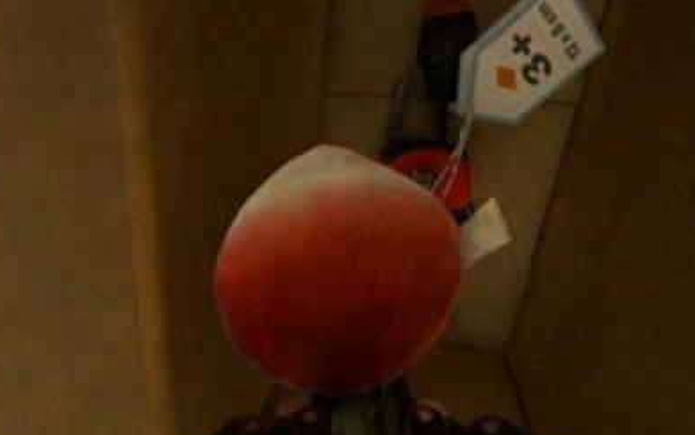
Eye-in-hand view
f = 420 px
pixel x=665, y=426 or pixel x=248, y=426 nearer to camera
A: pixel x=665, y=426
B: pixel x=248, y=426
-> B
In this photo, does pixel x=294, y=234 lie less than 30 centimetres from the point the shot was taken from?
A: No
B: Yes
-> B
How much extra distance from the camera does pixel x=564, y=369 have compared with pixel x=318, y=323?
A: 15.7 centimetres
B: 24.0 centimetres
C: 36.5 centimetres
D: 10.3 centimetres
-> A
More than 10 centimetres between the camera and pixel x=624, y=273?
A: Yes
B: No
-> A
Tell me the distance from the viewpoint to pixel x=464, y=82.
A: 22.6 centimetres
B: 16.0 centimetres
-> B
